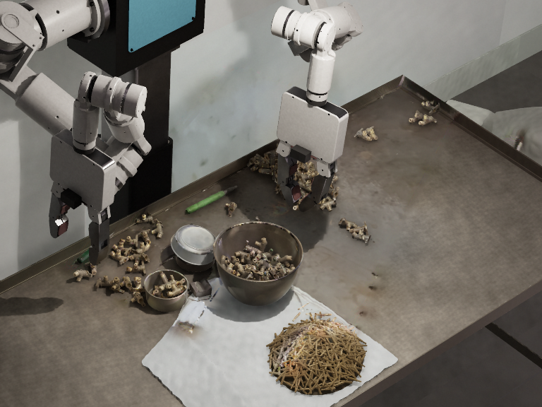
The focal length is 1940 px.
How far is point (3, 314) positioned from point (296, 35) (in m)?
0.893

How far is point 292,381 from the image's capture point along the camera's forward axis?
4.160 m

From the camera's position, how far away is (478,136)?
4.894m

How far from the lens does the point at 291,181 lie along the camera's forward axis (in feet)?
14.514

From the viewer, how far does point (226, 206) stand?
181.17 inches

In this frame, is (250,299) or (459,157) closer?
(250,299)

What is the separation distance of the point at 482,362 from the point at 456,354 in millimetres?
76

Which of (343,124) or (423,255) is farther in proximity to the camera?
(423,255)

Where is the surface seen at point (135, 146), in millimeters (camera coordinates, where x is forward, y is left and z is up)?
(4246, 296, 124)

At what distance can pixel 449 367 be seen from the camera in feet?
17.411

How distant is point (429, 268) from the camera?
14.739 feet

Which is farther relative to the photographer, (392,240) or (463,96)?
(463,96)

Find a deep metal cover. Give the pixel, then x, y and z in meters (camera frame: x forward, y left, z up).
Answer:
(195, 250), at (4.395, 0.170, -0.106)

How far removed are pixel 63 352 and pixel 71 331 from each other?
0.071 metres

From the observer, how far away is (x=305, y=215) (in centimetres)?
461.3

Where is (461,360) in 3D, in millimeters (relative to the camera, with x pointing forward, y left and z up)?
(5331, -525, -430)

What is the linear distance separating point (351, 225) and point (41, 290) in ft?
2.476

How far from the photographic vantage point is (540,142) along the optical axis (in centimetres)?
564.5
